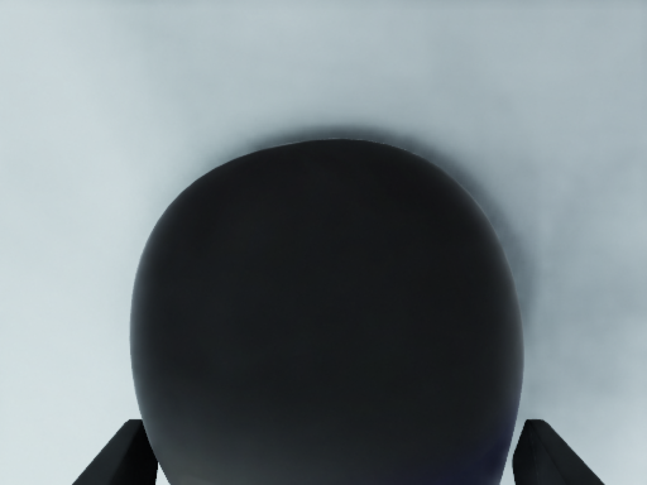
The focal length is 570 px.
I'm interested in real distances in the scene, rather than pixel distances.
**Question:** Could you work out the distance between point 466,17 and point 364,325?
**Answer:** Around 43 mm.

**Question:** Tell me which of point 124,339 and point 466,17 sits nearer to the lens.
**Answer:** Point 466,17.

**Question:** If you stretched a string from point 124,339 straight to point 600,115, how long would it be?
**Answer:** Around 98 mm.

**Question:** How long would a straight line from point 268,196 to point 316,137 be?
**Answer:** Around 15 mm.

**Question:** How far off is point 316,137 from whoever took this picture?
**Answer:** Around 86 mm.

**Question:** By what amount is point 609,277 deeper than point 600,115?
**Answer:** Around 23 mm.

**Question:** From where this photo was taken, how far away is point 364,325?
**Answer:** Around 78 mm.

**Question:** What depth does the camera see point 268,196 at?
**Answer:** Around 76 mm.

